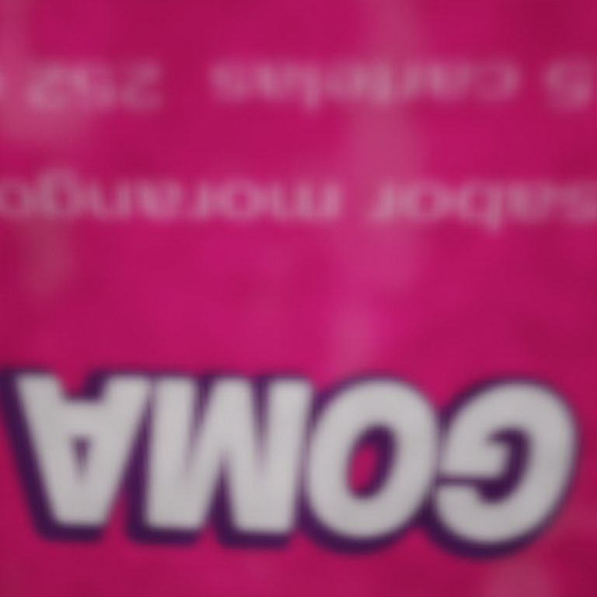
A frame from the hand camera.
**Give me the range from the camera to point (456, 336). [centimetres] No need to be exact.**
About 4 centimetres from the camera.

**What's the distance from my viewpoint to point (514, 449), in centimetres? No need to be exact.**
I'd estimate 4 centimetres.

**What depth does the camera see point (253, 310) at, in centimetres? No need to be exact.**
Around 4 centimetres.

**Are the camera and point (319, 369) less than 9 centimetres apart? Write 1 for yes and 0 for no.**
1

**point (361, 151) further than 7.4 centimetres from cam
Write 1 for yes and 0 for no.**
0

